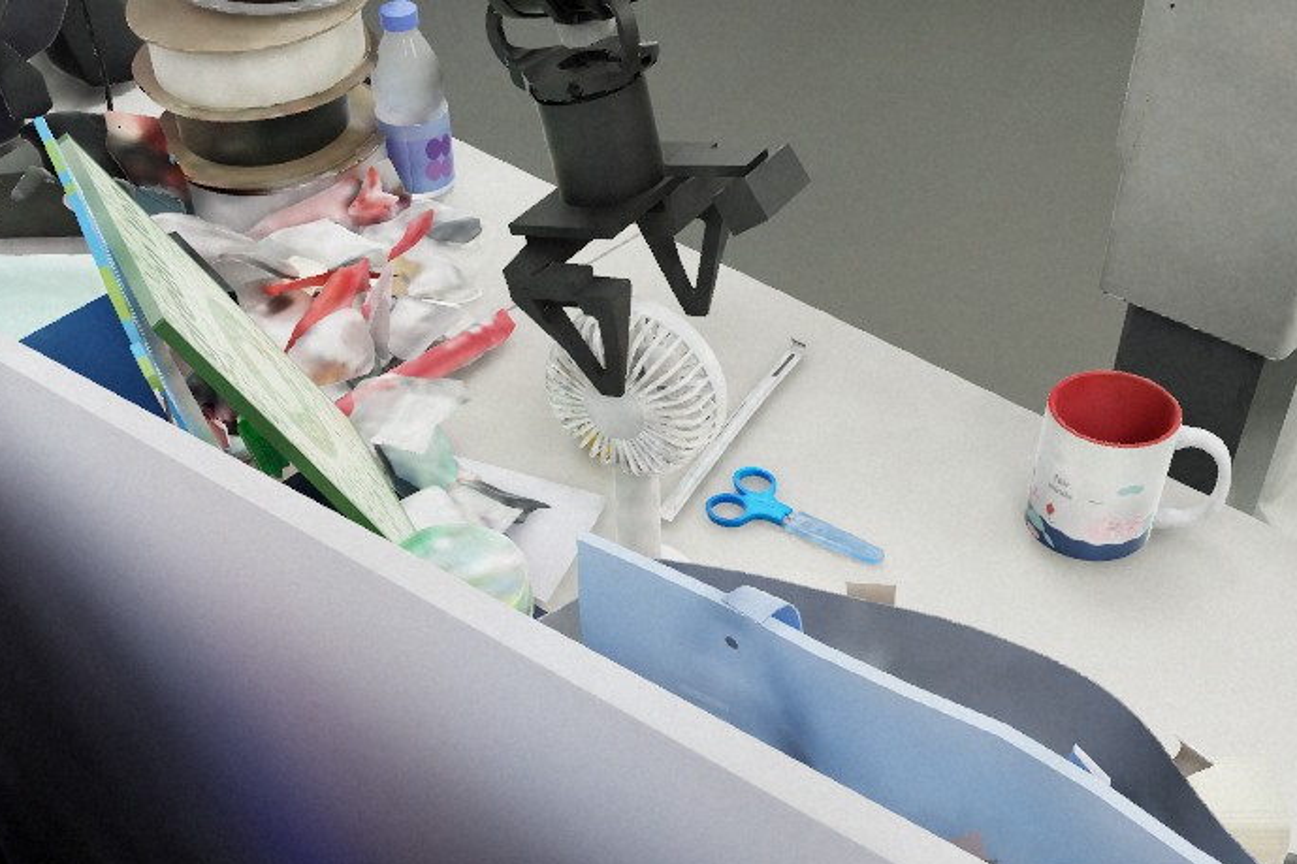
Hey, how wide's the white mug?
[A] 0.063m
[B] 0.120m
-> [B]
